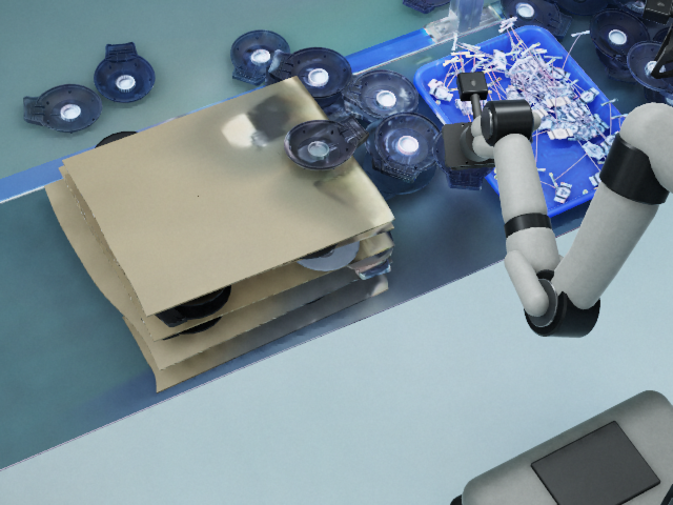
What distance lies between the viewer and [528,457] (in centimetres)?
269.0

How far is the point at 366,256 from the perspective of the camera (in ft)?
7.112

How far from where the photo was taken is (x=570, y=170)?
2.391 meters

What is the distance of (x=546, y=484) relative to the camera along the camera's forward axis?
264.8 centimetres

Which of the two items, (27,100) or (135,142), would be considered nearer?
(135,142)

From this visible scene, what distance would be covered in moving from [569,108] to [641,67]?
14.0cm

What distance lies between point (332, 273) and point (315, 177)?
151mm

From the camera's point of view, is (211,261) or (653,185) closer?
(653,185)

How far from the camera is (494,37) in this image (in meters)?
2.518

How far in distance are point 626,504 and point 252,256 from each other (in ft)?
3.239

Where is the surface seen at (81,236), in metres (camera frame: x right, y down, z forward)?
(-0.394, -0.025, 2.201)

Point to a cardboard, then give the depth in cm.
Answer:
(204, 198), 212.5 cm

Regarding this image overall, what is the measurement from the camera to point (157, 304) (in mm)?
2012

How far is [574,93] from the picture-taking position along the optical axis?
8.138 ft

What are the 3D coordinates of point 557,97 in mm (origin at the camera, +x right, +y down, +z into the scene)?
(382, -267, 2454)

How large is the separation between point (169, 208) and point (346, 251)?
10.85 inches

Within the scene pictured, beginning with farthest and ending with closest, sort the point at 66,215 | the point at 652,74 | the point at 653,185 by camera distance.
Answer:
the point at 652,74
the point at 66,215
the point at 653,185

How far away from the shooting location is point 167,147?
2176 millimetres
